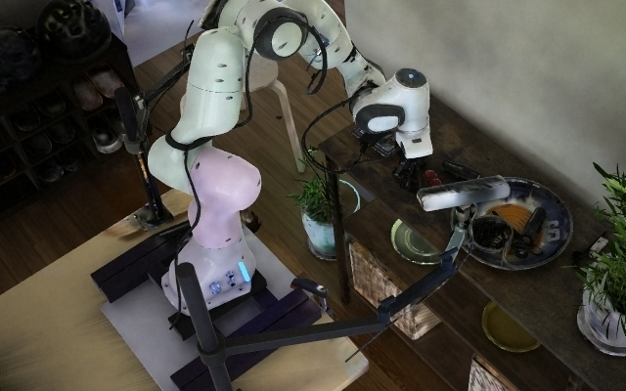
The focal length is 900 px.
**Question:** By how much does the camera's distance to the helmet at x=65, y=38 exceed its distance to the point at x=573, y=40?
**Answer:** 1.2 meters

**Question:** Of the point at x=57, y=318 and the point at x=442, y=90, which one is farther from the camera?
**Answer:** The point at x=442, y=90

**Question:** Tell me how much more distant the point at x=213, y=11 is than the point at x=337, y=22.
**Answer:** 0.3 meters

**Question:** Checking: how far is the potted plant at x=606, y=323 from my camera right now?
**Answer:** 1.9 meters

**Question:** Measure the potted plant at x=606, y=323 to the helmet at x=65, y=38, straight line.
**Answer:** 2.1 meters

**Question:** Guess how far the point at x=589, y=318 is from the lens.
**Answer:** 1.9 meters

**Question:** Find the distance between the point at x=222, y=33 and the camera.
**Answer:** 1.7 meters

